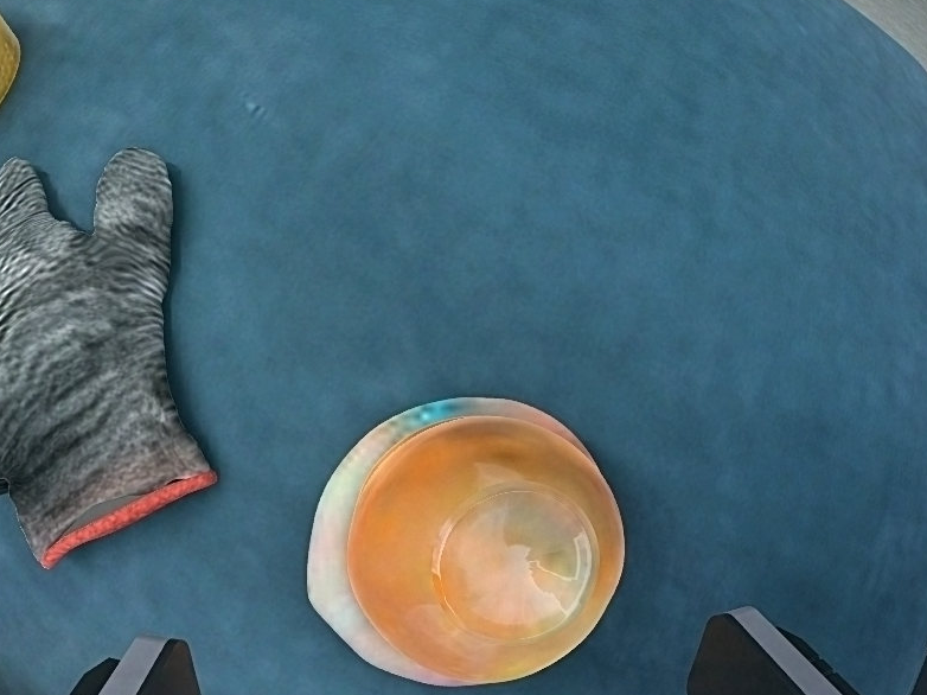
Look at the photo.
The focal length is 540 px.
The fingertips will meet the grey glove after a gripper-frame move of 11 cm to the left, 3 cm up and 6 cm forward.
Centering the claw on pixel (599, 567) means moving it 3 cm to the right and 0 cm up.
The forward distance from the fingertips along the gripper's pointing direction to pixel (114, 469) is 7 cm.
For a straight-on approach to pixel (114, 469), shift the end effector 9 cm to the left and 1 cm up.
